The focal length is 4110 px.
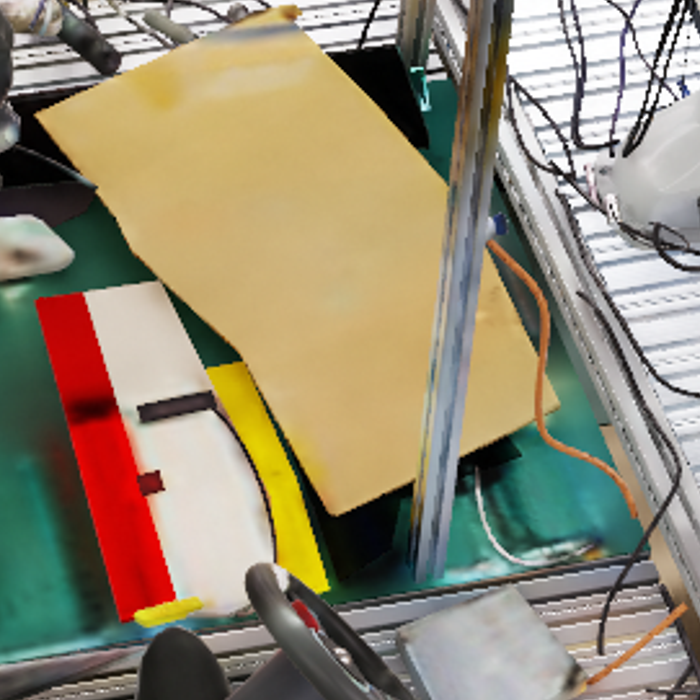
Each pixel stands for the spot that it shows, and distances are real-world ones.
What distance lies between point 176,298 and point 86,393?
0.541 ft

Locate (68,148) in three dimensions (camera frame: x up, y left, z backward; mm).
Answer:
(207, 289, -4226)

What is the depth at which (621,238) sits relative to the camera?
421.7 cm

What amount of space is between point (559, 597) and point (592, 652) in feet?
0.246

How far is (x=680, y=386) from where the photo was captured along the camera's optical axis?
4089mm

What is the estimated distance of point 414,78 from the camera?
4378 millimetres

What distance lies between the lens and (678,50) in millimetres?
4421

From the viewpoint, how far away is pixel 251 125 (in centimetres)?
426.0

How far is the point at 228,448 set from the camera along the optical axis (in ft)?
13.217

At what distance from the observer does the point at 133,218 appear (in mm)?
4180

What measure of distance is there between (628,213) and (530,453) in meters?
0.310

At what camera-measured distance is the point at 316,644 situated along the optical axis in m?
3.546

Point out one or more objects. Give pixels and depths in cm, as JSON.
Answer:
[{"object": "light grey square box", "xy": [502, 654], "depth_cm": 386.7}, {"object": "whitish rounded block", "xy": [21, 254], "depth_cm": 414.5}, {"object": "cardboard sheet", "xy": [218, 161], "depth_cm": 423.0}]

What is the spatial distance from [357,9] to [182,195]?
390 millimetres

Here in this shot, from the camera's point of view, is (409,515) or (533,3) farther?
(533,3)

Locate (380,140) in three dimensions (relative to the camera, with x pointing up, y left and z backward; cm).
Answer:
(21.7, -3.2, -426.1)
